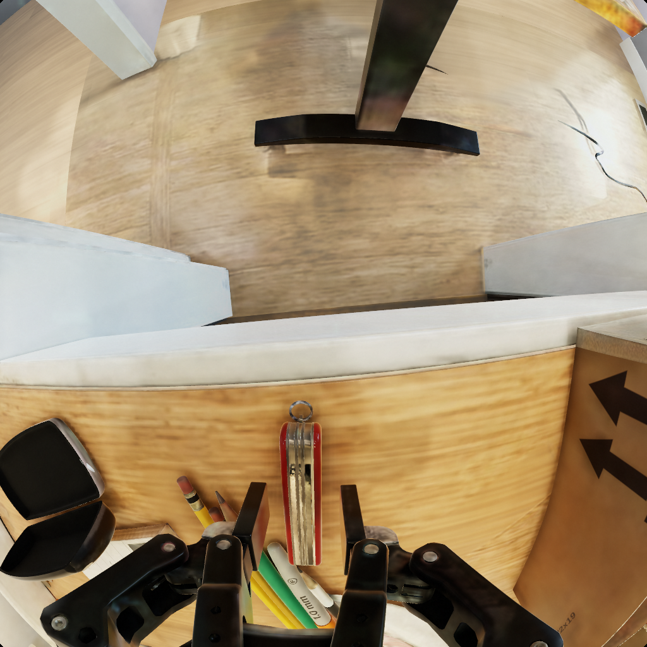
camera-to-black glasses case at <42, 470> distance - 14.7 centimeters
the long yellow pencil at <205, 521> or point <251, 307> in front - the long yellow pencil at <205, 521>
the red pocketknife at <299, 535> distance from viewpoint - 12.9 centimeters
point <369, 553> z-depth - 7.9 centimeters
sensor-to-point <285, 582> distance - 15.1 centimeters
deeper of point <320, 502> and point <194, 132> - point <194, 132>
